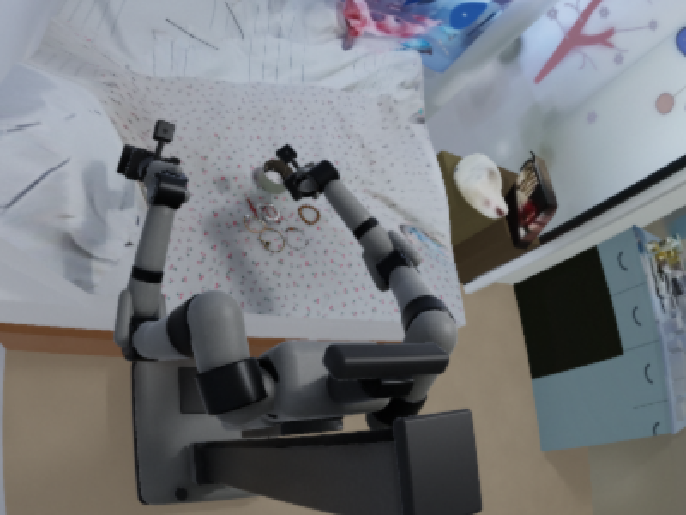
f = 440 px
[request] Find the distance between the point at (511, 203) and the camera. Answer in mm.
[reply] Looks like 1872 mm.
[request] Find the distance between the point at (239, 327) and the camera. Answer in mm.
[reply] Looks like 596 mm.
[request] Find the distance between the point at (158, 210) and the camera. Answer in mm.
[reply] Looks like 755 mm.
